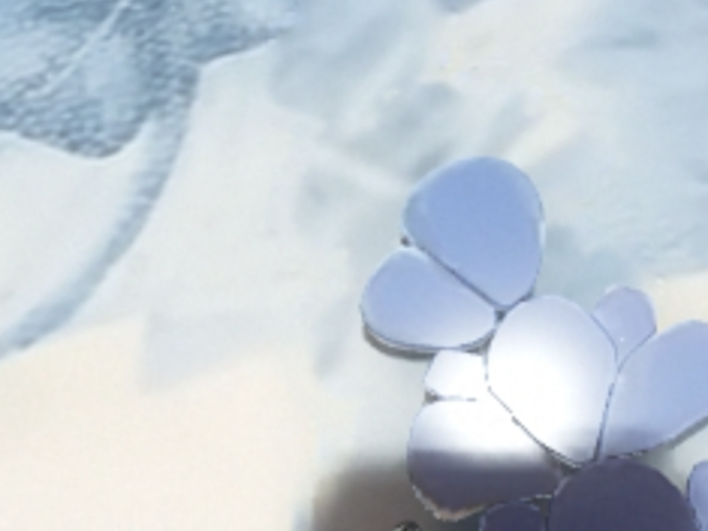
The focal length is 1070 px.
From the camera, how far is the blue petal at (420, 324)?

134 mm

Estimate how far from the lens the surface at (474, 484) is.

127 mm

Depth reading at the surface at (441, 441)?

129 mm

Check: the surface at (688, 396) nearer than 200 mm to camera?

yep

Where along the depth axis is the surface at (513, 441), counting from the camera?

128 mm

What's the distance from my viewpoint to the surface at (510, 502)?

126 mm

